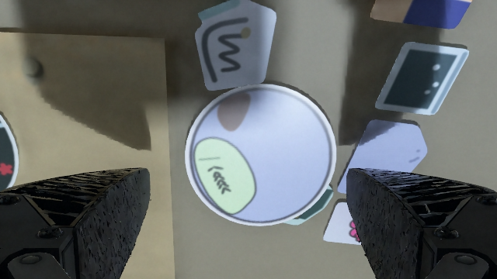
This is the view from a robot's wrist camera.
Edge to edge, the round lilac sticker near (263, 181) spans 5.3 centimeters.
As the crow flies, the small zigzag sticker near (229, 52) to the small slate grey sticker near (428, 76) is 6.4 centimeters.
